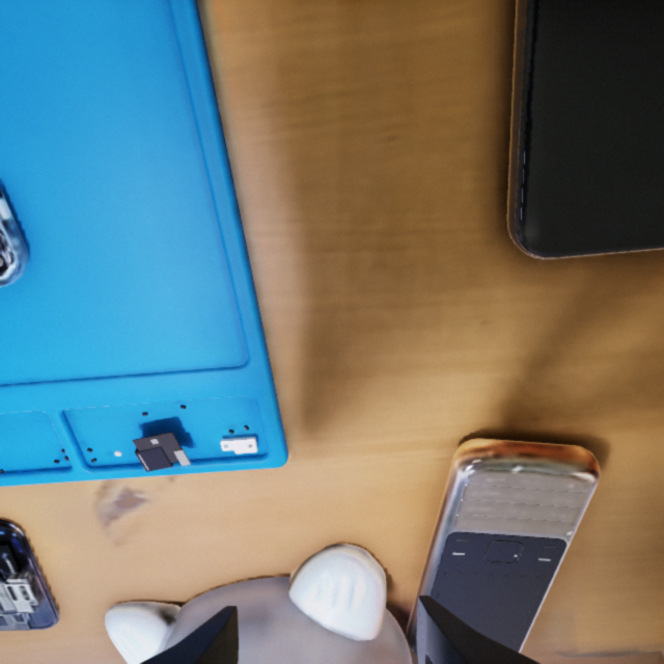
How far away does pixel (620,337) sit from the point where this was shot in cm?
18.8 cm
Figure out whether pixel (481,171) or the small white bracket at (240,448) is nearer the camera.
Pixel (481,171)
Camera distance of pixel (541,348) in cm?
19.0 cm
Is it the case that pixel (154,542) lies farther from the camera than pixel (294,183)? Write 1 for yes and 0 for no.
1
